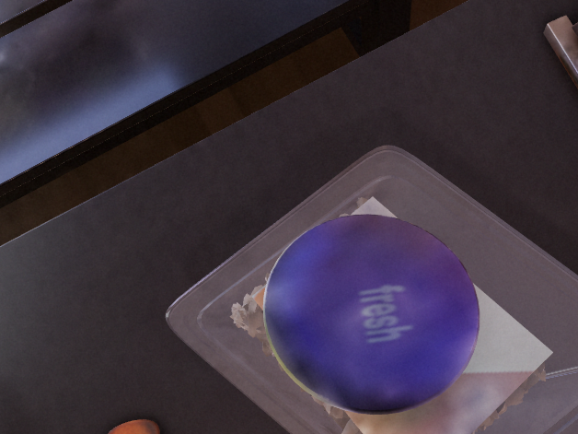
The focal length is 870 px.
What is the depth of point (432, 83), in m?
0.55
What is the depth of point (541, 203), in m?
0.53
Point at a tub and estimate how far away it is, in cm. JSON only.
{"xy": [370, 317], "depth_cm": 39.0}
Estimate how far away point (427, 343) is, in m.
0.39
